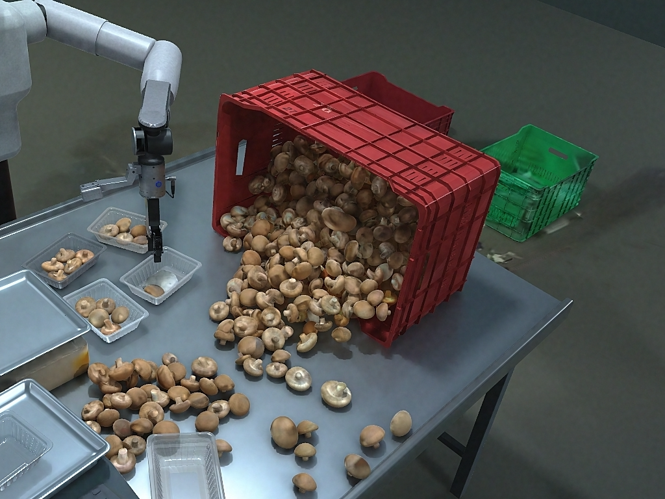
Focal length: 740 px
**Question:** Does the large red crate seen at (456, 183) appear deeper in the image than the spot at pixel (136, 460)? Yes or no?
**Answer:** Yes

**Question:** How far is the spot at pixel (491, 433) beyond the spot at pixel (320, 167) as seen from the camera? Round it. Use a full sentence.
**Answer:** Compared with the spot at pixel (320, 167), the spot at pixel (491, 433) is farther from the lens by 0.7 meters.

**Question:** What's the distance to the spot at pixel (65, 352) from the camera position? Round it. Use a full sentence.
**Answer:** The distance from the camera to the spot at pixel (65, 352) is 1.5 meters.

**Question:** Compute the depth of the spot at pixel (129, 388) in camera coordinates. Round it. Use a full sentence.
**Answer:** Seen from the camera, the spot at pixel (129, 388) lies at a depth of 1.5 meters.

